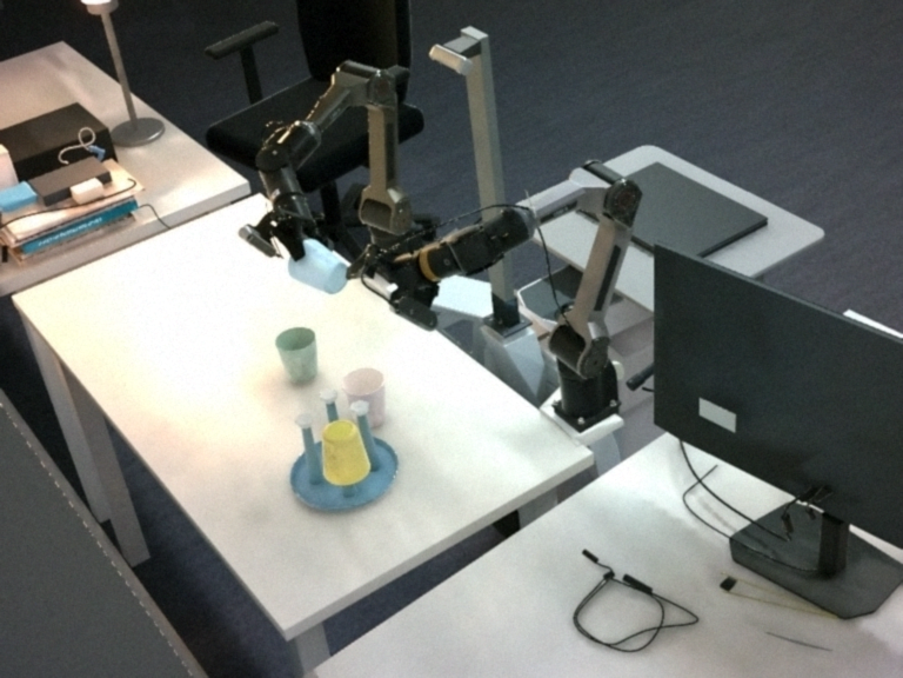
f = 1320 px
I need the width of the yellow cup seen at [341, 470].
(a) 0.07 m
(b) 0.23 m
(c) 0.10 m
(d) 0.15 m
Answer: a
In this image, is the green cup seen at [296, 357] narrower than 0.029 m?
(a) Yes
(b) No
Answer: b
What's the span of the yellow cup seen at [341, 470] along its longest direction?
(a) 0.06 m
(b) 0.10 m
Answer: b
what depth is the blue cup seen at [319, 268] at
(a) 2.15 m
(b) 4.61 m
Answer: a
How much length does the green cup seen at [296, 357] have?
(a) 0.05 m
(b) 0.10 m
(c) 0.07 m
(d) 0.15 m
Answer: b
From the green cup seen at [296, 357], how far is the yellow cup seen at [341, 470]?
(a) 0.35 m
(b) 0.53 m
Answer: a
